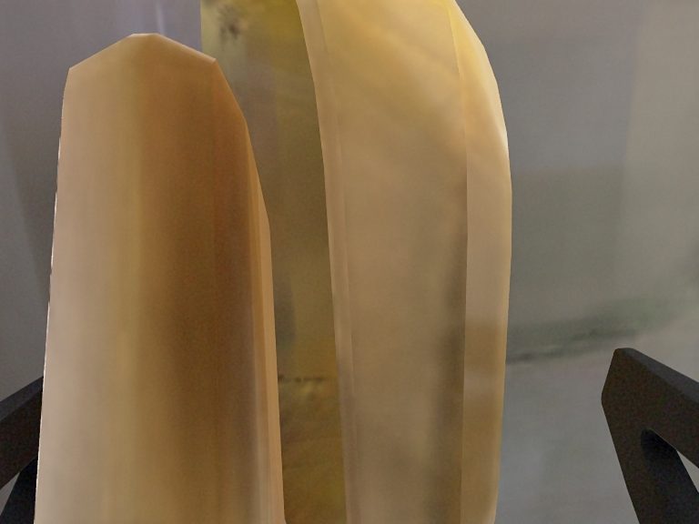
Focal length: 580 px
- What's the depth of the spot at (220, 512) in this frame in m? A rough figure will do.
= 0.07
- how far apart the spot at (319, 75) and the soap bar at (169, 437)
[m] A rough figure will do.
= 0.05
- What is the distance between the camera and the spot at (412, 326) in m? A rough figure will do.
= 0.07
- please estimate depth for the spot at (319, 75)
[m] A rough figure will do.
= 0.07
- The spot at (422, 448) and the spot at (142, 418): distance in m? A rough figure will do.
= 0.04
